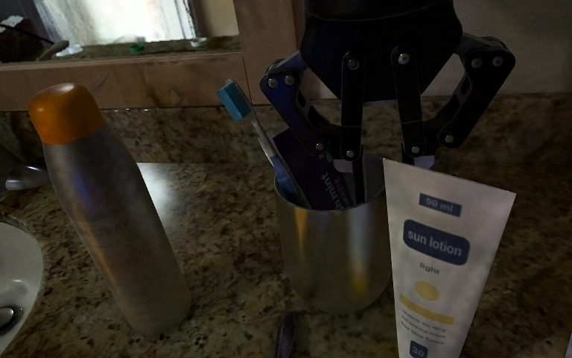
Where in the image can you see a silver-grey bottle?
[134, 233]

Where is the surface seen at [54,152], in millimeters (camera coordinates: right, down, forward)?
(-133, -15, 245)

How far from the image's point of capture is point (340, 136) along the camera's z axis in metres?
0.26

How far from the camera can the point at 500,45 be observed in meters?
0.22

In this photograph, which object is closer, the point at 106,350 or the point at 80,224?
the point at 80,224

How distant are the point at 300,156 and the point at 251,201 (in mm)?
172

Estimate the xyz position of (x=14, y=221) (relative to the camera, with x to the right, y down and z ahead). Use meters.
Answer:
(-0.320, 0.050, 0.502)

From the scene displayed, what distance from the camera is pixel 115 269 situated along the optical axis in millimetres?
291

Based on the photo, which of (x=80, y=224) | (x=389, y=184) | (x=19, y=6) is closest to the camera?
(x=389, y=184)

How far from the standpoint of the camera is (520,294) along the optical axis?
32.3 centimetres

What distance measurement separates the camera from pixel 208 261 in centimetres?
39.8

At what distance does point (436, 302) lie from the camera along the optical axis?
220 millimetres

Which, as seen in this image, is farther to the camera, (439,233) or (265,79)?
(265,79)

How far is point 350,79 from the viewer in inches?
8.96

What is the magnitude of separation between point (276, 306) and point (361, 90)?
19.5cm

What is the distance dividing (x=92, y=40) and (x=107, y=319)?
31.8 cm

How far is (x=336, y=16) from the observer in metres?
0.20

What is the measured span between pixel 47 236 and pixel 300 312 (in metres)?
0.30

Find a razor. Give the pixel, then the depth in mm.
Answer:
(286, 336), 307 mm

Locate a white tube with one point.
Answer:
(442, 233)
